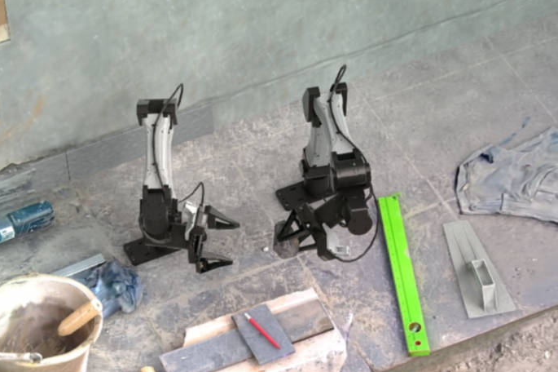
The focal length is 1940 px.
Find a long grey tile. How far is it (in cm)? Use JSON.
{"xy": [195, 363], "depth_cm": 437.6}
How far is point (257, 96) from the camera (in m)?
5.011
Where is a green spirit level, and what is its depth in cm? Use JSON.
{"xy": [409, 295], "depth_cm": 456.7}
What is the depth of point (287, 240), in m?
4.378
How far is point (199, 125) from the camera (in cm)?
497.9
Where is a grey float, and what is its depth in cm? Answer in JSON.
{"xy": [472, 265], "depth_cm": 458.3}
